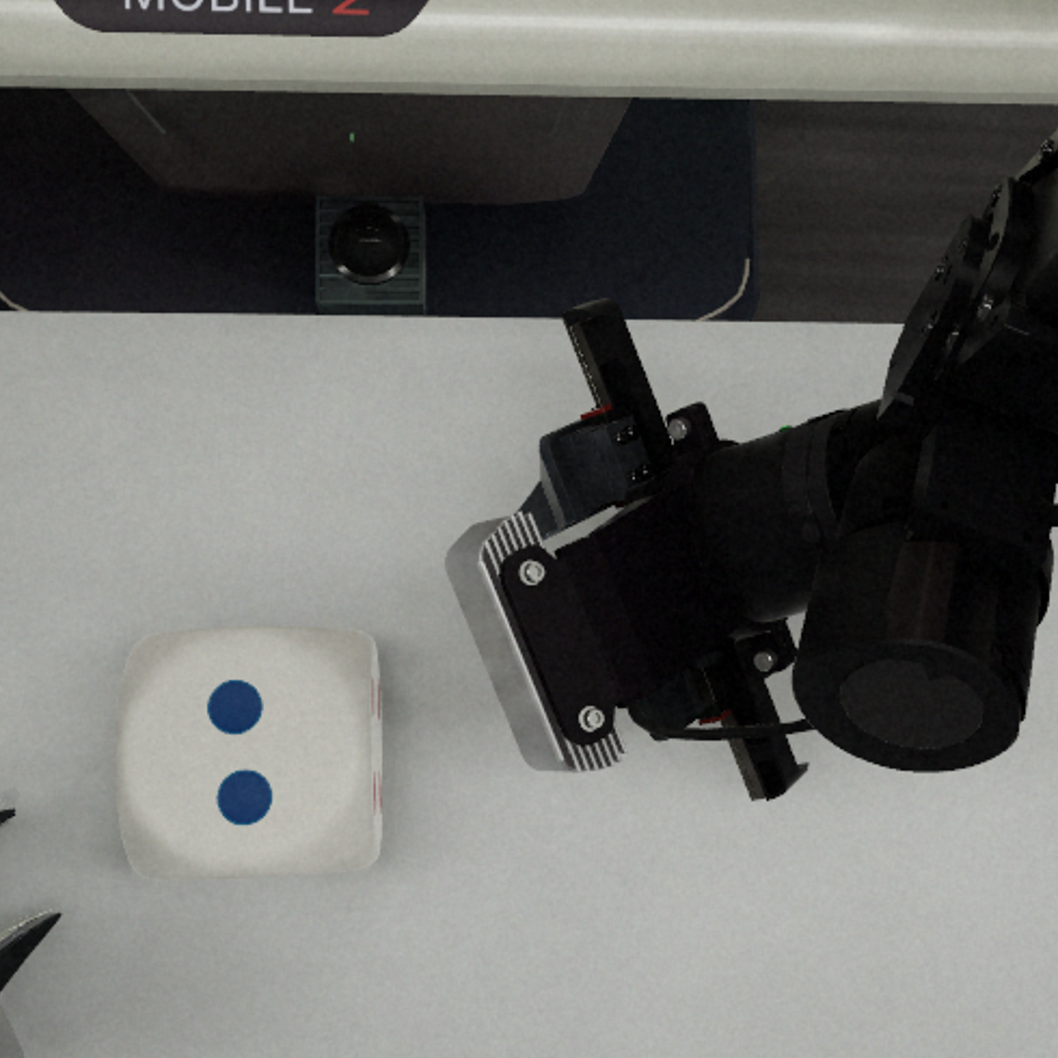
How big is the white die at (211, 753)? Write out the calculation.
True size ≈ 8.8 cm
Opposite edges: (114, 753), (382, 753)
Apparent size = 382 - 114 = 268 px
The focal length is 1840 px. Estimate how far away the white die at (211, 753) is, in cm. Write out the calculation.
Distance = focal length × true size / apparent size = 1840 × 8.8 / 268 = 60.4 cm
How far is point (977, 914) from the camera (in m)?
0.698
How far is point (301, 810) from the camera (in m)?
0.595
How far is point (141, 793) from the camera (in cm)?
59.0
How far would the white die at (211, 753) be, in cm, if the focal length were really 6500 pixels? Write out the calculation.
Distance = focal length × true size / apparent size = 6500 × 8.8 / 268 = 213.4 cm
